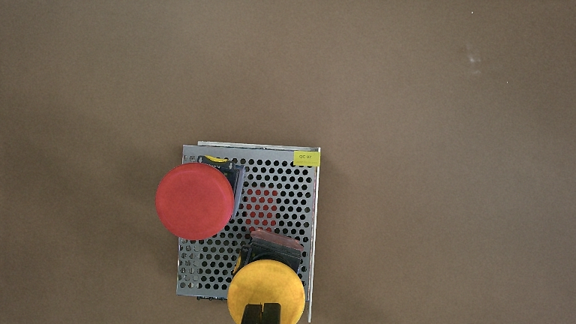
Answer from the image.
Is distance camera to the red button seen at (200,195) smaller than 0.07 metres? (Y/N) N.
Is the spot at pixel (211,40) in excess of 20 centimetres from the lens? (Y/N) Y.
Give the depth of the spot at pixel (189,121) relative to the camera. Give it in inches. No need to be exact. 11 inches.
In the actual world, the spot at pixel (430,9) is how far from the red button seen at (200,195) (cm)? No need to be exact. 24 centimetres.
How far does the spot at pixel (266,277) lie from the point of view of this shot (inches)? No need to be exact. 7 inches.
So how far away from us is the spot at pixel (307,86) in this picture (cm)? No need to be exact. 28 centimetres.
